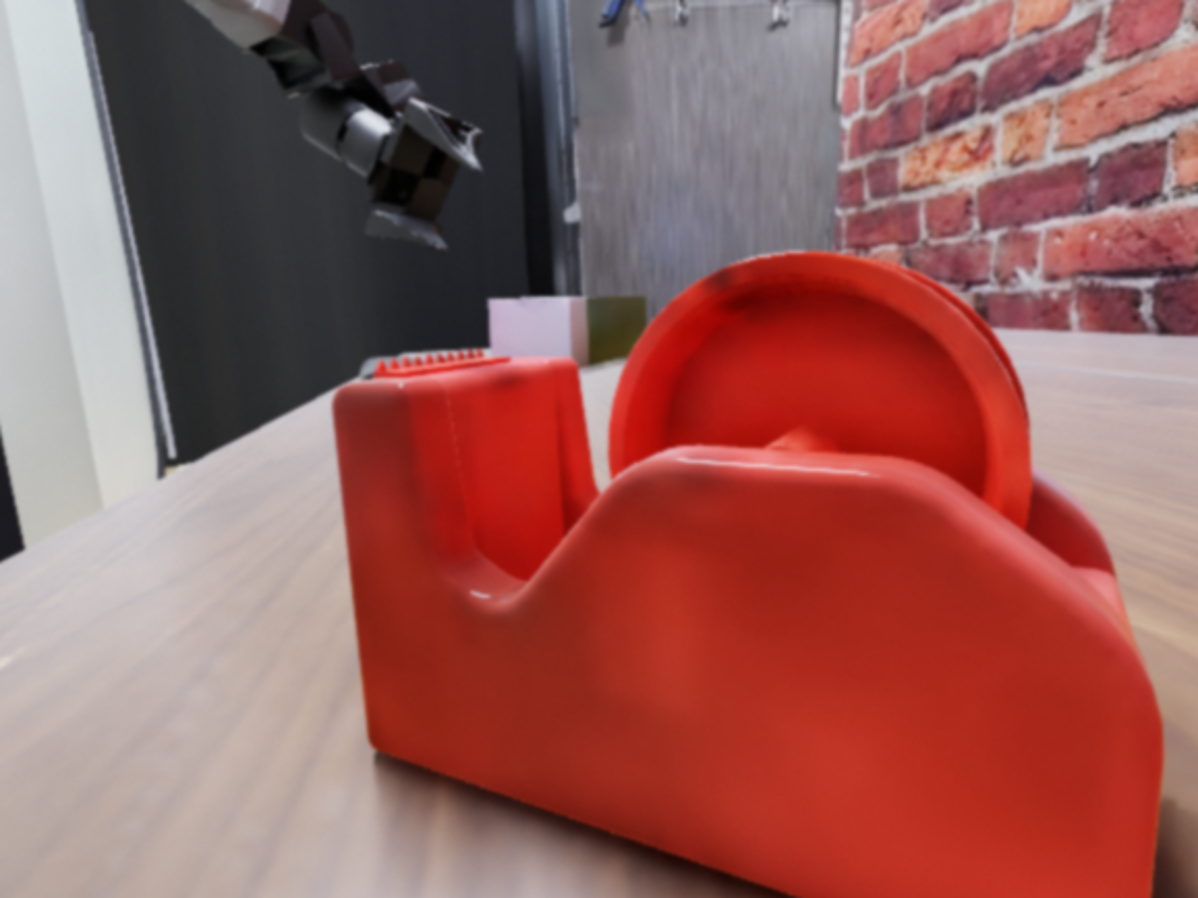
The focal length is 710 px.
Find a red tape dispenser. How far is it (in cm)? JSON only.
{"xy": [946, 755], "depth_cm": 5.5}
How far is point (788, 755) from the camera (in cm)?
6.1
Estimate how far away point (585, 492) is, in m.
0.103
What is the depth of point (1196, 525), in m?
0.157
